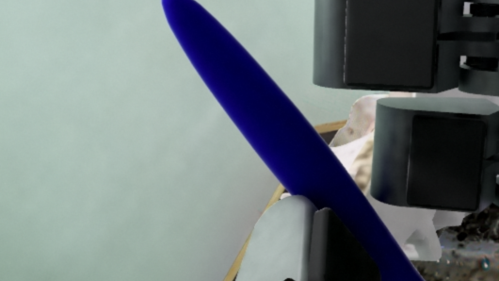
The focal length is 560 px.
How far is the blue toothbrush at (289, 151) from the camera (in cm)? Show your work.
Actual size ≈ 1.3 cm
Endpoints: (268, 168), (316, 130)
Size in the image = √((316 − 268)² + (168 − 130)²) = 61 px
Distance = focal length × actual size ÷ size in the image = 560 × 1.3 ÷ 61 = 11.9 cm
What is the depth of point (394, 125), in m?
0.125
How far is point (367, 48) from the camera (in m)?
0.113
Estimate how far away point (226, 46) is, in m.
0.114
